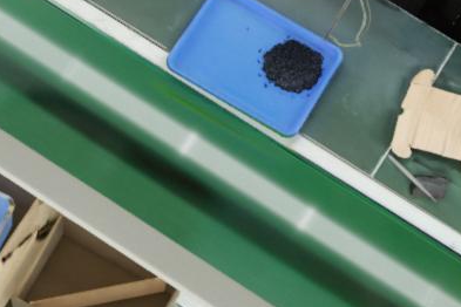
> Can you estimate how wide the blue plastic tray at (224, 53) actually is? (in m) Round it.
0.3
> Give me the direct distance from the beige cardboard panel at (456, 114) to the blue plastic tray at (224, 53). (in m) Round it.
0.5
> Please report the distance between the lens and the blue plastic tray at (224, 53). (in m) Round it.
2.8
